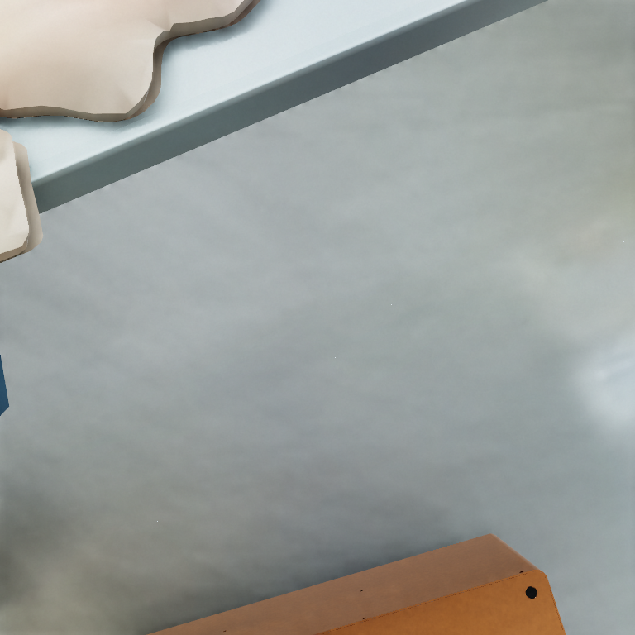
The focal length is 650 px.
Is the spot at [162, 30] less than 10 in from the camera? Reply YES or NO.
YES.
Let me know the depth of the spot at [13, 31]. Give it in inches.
That's 7.3 in.
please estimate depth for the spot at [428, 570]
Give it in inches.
That's 30.8 in.
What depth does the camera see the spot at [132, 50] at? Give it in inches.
That's 7.2 in.
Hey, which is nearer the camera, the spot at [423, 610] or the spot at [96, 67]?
The spot at [96, 67] is nearer.
